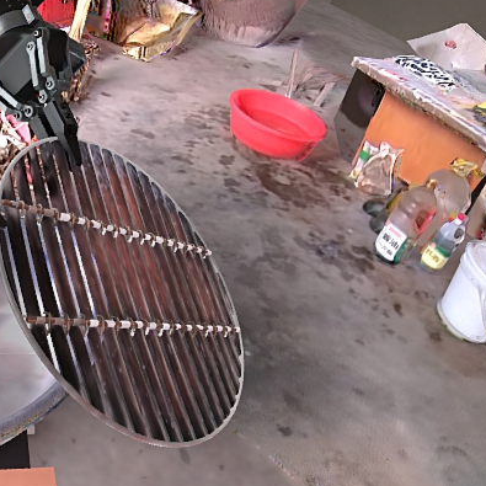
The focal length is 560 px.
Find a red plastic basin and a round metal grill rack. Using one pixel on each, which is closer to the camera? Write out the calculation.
Red plastic basin: at (260, 131), depth ≈ 181.7 cm
Round metal grill rack: at (42, 209), depth ≈ 36.8 cm
Comparison: 36.8 < 181.7
Answer: round metal grill rack
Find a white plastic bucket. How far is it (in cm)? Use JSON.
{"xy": [476, 313], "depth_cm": 148.8}
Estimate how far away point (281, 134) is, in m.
1.797
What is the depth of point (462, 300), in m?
1.511
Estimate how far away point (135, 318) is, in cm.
41.7
